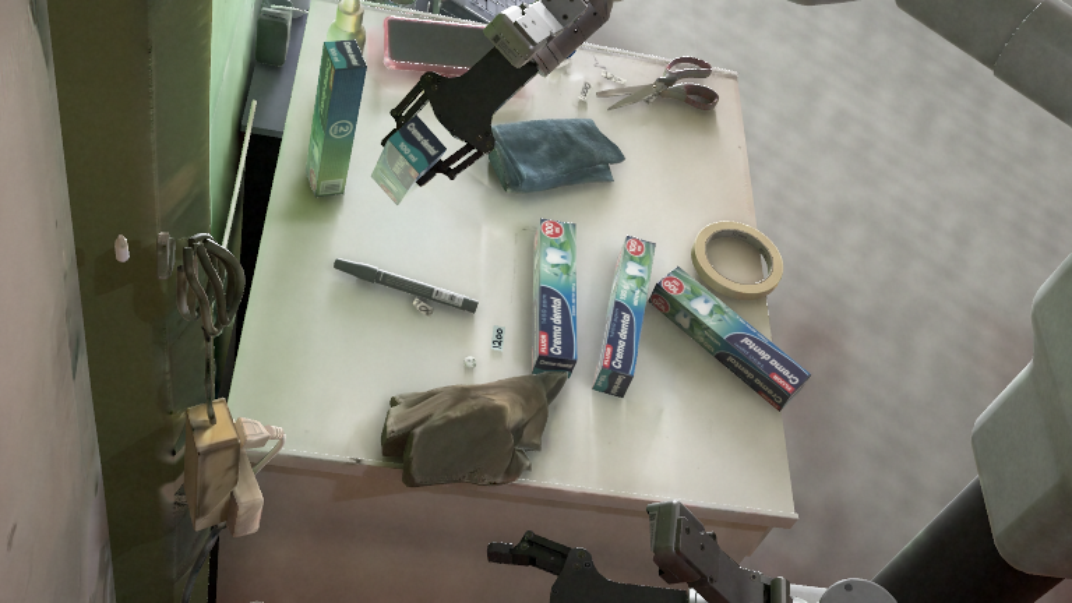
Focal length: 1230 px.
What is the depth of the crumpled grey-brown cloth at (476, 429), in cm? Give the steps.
Actual span ≈ 9.6 cm
Endpoints: (470, 383), (485, 485)
Span in pixels = √((485 − 470)² + (485 − 383)²) = 103 px
Depth = focal length × actual span / span in pixels = 1230 × 9.6 / 103 = 114.6 cm
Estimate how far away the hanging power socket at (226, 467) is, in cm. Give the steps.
Actual span ≈ 5.3 cm
Endpoints: (184, 478), (249, 462)
Span in pixels = √((249 − 184)² + (478 − 462)²) = 67 px
Depth = focal length × actual span / span in pixels = 1230 × 5.3 / 67 = 97.3 cm
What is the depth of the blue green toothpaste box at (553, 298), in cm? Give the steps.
Actual span ≈ 4.5 cm
Endpoints: (533, 298), (576, 298)
Span in pixels = 576 − 533 = 43 px
Depth = focal length × actual span / span in pixels = 1230 × 4.5 / 43 = 128.7 cm
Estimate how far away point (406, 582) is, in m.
1.334
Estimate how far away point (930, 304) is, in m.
2.737
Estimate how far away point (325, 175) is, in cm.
128.4
